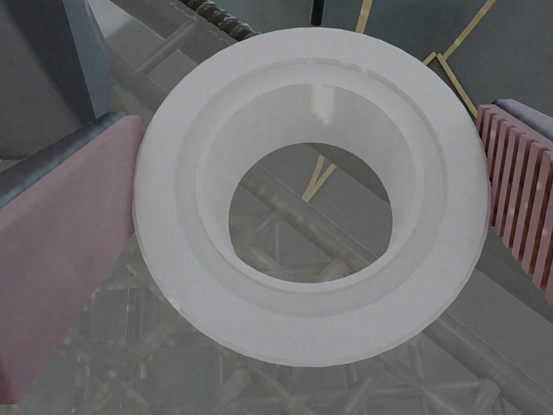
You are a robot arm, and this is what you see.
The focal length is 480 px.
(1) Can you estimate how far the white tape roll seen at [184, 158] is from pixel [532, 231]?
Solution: 63mm
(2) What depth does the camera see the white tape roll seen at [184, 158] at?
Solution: 95mm
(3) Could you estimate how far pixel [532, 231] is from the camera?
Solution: 72mm
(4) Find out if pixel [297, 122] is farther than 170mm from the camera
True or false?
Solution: false
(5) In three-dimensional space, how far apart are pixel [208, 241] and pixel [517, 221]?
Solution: 53mm
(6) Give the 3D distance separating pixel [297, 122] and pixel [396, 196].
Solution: 28mm
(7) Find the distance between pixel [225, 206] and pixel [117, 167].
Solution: 34mm
